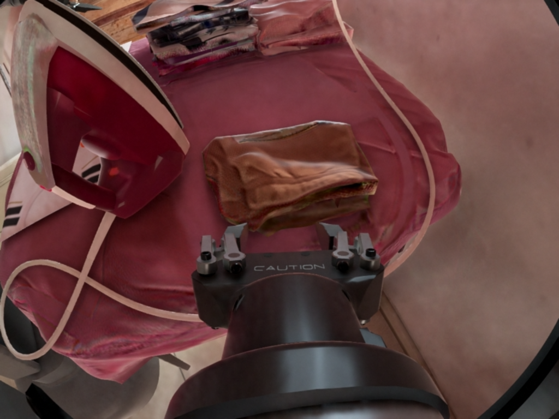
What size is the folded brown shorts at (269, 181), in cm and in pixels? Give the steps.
Real span ≈ 16.1 cm
Edge pixels: (213, 191), (370, 165)
Apparent span = sqrt((370 - 213)^2 + (191 - 165)^2) = 159 px
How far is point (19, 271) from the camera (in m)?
0.202
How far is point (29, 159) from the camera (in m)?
0.127
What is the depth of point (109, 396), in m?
0.463
